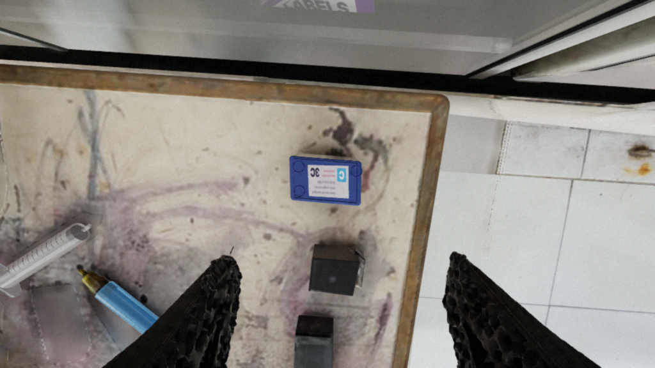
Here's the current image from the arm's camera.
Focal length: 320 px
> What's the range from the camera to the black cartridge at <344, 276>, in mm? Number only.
217
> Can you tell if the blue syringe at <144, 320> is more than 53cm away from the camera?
nope
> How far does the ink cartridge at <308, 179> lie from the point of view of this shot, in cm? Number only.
19.4
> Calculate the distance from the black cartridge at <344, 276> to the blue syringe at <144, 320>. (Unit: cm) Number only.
15.6
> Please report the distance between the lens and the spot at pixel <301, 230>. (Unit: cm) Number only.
24.1
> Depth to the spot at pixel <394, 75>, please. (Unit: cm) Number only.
65.4
